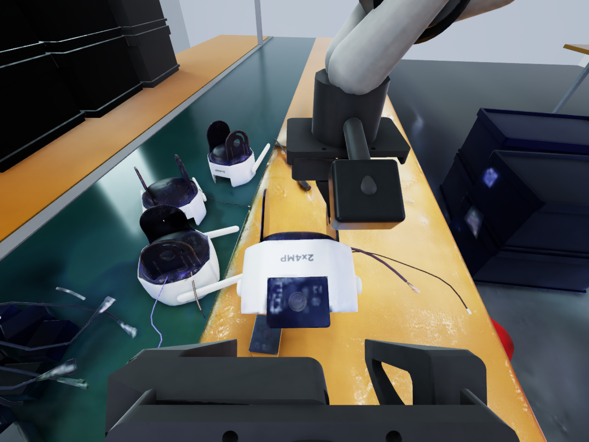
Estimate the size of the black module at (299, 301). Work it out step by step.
Real size: about 5.2 cm
Endpoints: (266, 302), (328, 301)
Size in the image = sqrt((328 - 266)^2 + (302 - 301)^2) = 62 px
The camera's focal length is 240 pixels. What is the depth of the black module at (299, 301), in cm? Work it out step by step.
Distance from the camera = focal length * real size / size in the image = 240 * 5.2 / 62 = 20.1 cm
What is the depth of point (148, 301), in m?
0.419
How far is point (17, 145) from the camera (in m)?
0.724
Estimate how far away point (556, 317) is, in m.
1.132
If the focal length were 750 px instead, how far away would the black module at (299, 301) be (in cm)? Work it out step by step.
Distance from the camera = focal length * real size / size in the image = 750 * 5.2 / 62 = 62.9 cm
